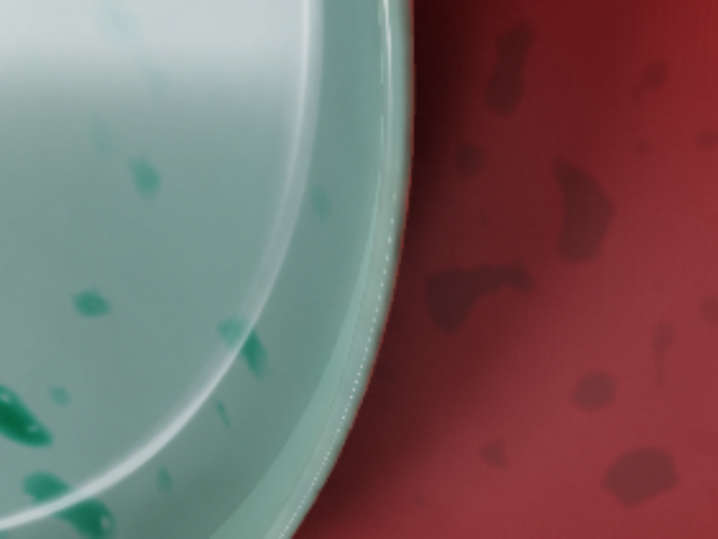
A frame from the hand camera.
Q: What depth does the camera see the spot at pixel (407,98) at?
A: 15 centimeters.
Q: How far off is the spot at pixel (581,348) from whoever took this picture?
A: 18 centimeters.
Q: Please report the distance between the lens and the spot at pixel (249,328).
A: 19 centimeters.
Q: Need to know the nearer one: the spot at pixel (313,31) or the spot at pixel (100,348).
A: The spot at pixel (313,31).
